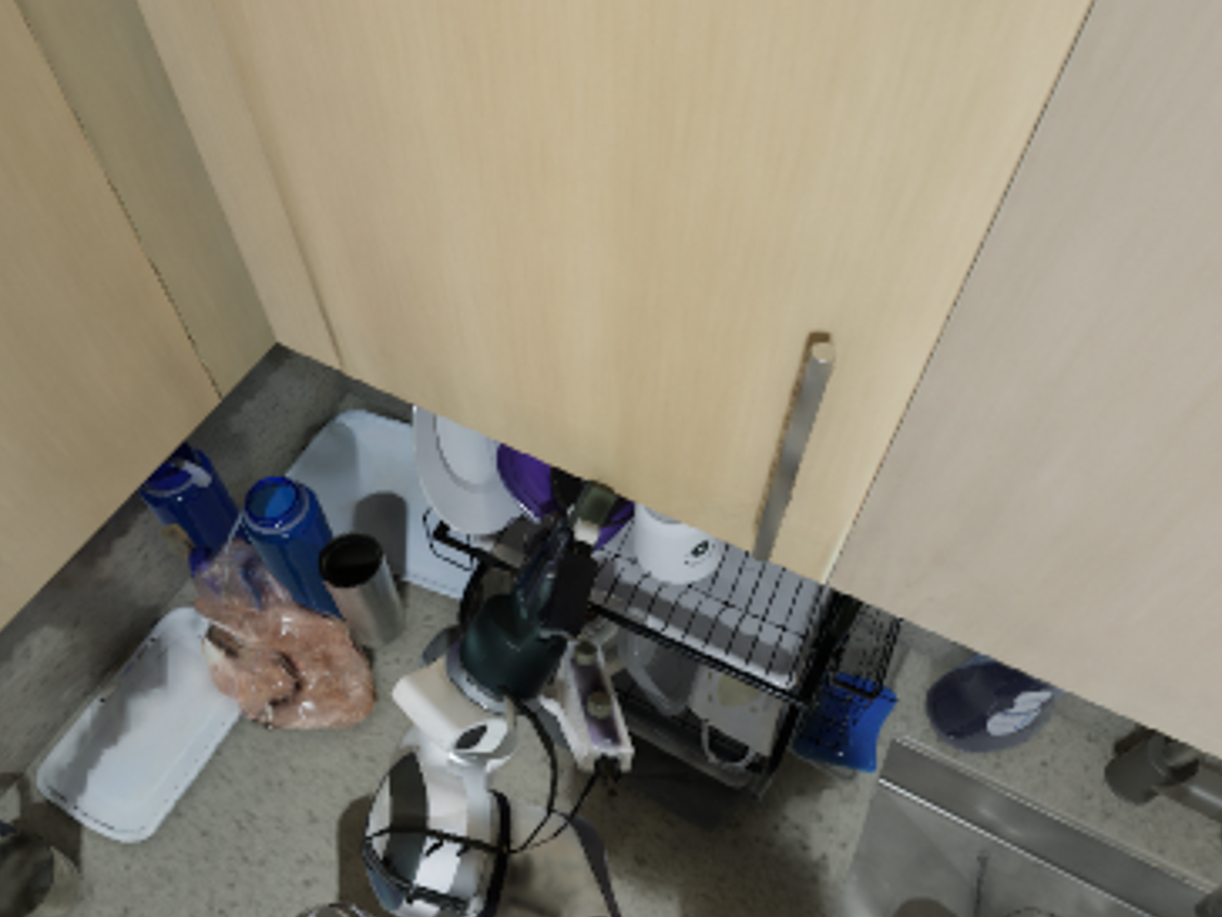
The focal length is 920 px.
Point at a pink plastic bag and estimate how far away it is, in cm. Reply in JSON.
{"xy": [300, 686], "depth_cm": 116.2}
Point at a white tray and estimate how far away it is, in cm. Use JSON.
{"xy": [182, 723], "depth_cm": 117.4}
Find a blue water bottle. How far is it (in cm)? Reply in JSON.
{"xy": [290, 529], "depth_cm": 106.7}
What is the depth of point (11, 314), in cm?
55.2
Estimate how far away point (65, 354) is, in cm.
59.9
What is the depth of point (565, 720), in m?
0.708
